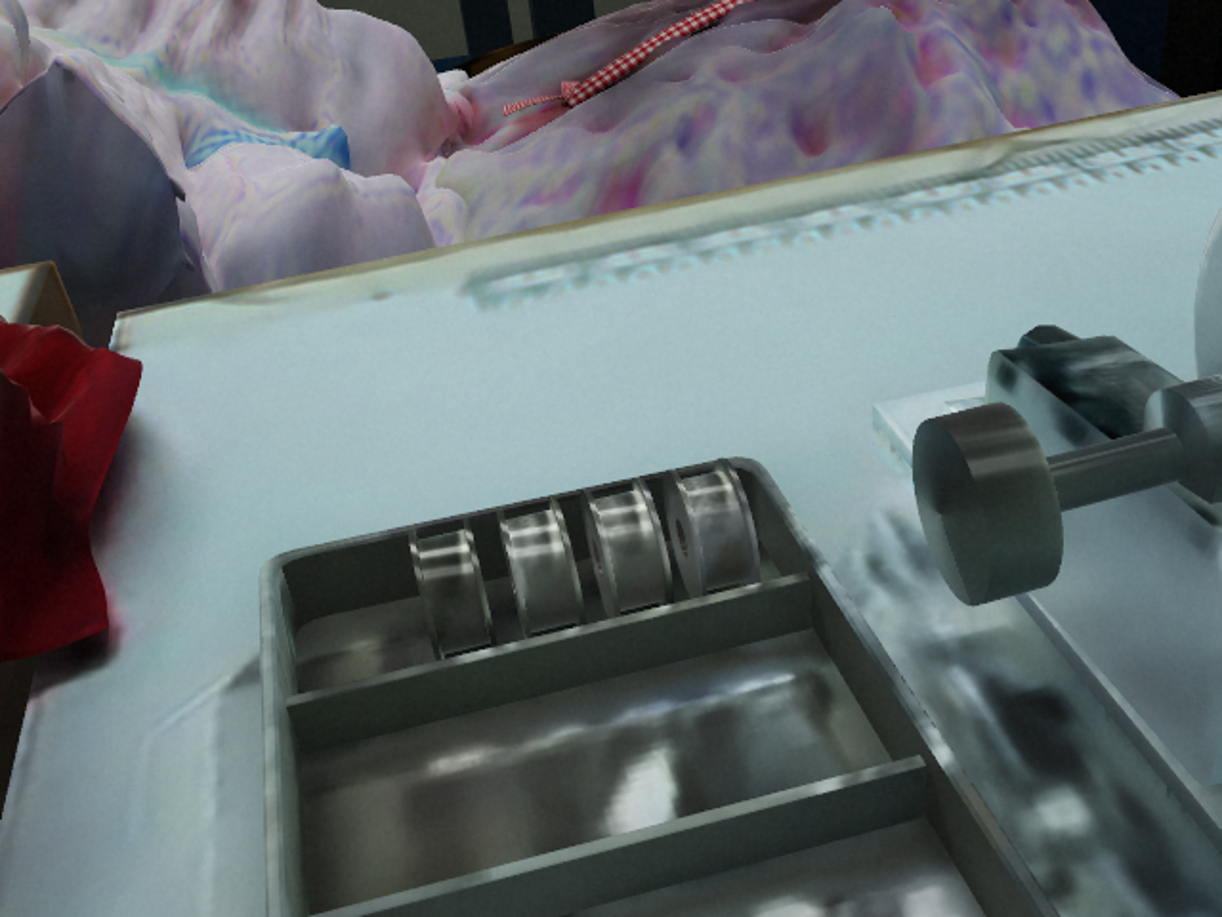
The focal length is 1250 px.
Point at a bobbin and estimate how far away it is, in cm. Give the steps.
Position in the image: (529, 535)
Edge pixels: (529, 513), (555, 626)
Apparent span = sqrt((555 - 529)^2 + (626 - 513)^2) = 116 px
Physical span: about 1.7 cm
Distance from the camera = focal length * physical span / apparent span = 1250 * 1.7 / 116 = 18.3 cm
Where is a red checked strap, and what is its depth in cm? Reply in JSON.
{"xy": [613, 69], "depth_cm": 60.0}
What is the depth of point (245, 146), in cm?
49.2
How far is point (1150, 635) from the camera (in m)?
0.15
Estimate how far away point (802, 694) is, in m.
0.17
